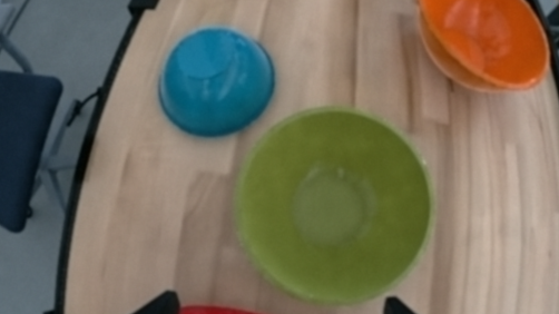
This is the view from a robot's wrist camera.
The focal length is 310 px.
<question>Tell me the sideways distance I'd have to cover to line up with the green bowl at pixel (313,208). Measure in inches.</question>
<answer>My estimate is 0.8 in to the right.</answer>
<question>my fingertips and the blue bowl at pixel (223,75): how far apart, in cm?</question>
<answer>It's 26.2 cm.</answer>
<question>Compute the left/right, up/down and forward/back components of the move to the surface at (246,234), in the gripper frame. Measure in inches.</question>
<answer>It's 1.5 in to the left, 2.2 in down and 5.5 in forward in the gripper's frame.</answer>
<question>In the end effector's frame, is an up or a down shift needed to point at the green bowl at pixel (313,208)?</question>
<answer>It's down in the gripper's frame.</answer>
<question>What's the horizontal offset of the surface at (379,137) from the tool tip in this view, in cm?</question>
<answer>Close to 8.7 cm to the right.</answer>
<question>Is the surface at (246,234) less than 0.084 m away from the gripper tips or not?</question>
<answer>nope</answer>
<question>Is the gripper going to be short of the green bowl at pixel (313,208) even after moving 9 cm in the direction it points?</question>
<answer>yep</answer>
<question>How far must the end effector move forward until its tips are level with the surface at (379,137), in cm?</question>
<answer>21.3 cm ahead.</answer>
